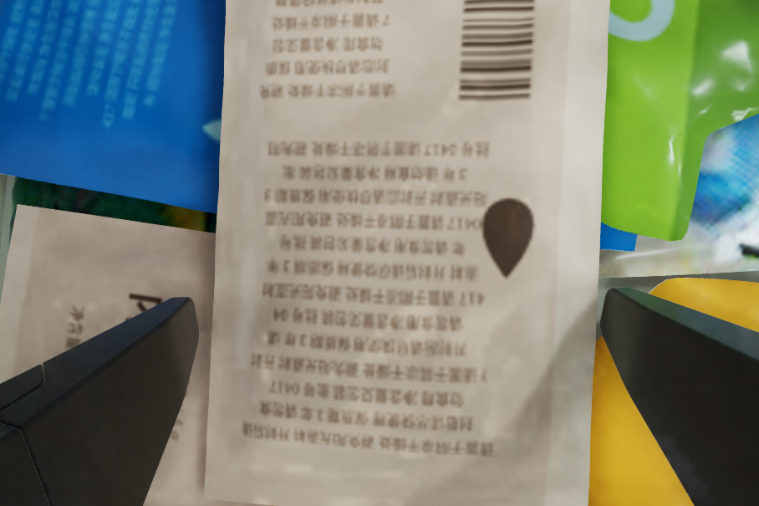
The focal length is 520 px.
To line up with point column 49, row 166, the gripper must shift left.
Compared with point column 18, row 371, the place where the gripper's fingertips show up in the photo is higher.
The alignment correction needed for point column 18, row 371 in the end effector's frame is 93 millimeters to the left and 22 millimeters down.
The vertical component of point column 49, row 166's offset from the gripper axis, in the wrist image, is 24 millimeters up.
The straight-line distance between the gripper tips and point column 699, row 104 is 82 millimeters.
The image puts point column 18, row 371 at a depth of 130 millimeters.
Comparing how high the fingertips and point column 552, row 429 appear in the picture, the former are higher.
